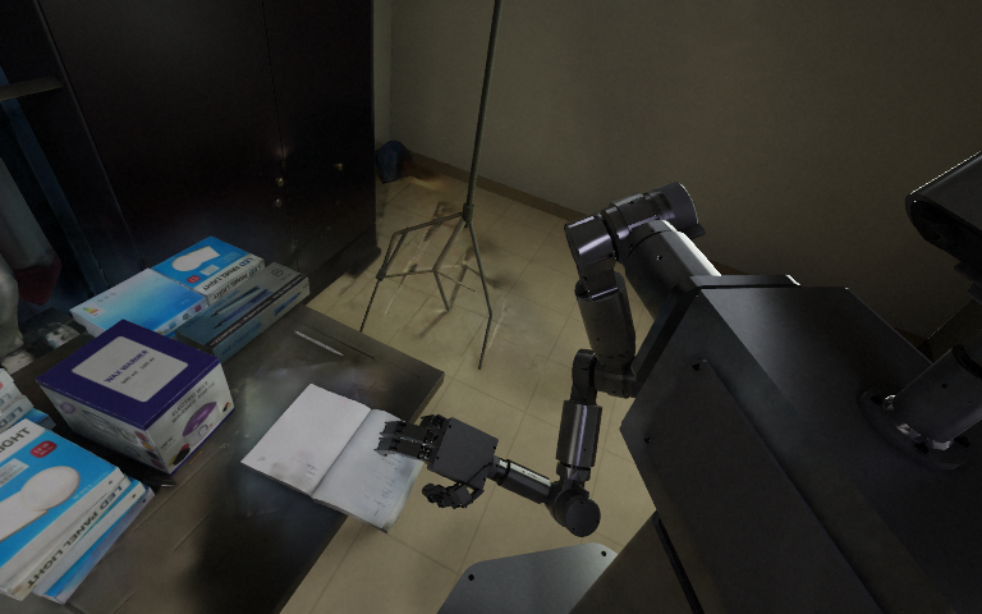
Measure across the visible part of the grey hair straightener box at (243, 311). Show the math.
Physical size ≈ 12.5 cm
Opposite edges: (230, 291), (259, 333)
Size in pixels = √((259 - 230)² + (333 - 291)²) = 51 px
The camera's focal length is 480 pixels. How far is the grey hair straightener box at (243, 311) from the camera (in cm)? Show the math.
Depth = focal length · physical size / size in pixels = 480 · 12.5 / 51 = 117.6 cm
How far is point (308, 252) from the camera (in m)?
2.031
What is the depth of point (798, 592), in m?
0.342
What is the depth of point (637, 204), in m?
0.656
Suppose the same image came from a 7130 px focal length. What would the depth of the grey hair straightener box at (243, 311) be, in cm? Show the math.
Depth = focal length · physical size / size in pixels = 7130 · 12.5 / 51 = 1747.5 cm
